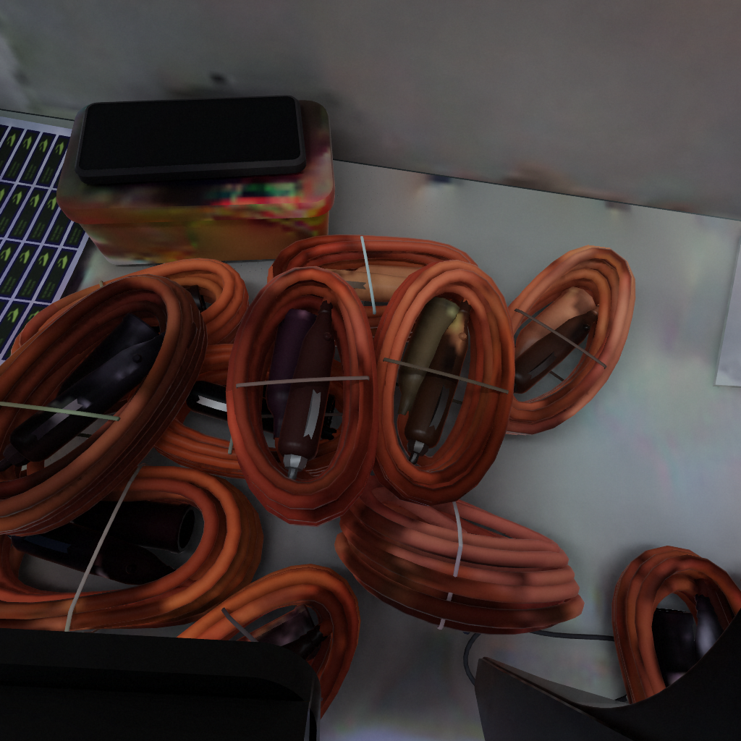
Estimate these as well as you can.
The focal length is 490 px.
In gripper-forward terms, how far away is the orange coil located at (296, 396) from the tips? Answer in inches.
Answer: ~4.8 in
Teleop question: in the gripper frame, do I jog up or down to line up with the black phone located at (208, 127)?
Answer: Up
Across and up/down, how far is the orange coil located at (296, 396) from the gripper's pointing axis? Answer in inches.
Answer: Left by 1.3 in / up by 1.4 in
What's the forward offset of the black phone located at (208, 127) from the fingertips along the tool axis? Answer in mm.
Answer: ~259 mm
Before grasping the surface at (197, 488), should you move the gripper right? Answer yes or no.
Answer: No
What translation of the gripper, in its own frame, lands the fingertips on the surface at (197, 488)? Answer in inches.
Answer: Left by 3.5 in / down by 0.6 in / forward by 4.6 in
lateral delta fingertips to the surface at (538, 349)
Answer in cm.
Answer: Right by 11.1 cm
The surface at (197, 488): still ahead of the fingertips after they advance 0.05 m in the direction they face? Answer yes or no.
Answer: Yes
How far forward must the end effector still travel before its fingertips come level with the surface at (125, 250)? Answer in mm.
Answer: ~253 mm
